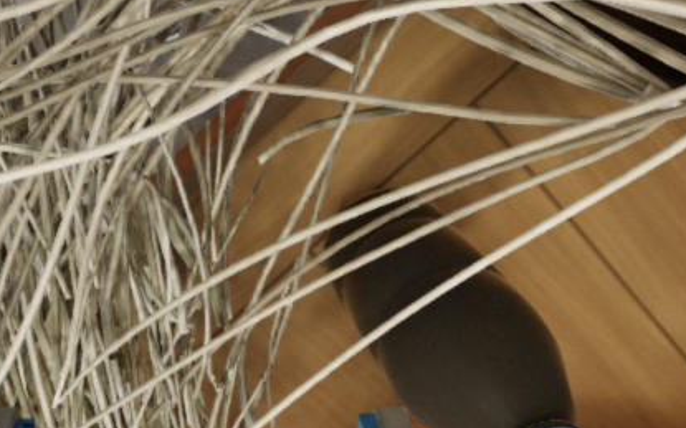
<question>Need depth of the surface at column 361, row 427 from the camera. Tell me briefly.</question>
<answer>Estimated at 17.8 centimeters.</answer>
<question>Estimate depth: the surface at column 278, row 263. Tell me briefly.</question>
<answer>Estimated at 51.4 centimeters.</answer>
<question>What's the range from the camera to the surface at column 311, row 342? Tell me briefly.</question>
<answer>Looks like 54.0 centimeters.</answer>
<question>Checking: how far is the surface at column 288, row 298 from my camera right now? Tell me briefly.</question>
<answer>I'd say 36.4 centimeters.</answer>
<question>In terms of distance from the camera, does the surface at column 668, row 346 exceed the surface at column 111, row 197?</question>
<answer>yes</answer>
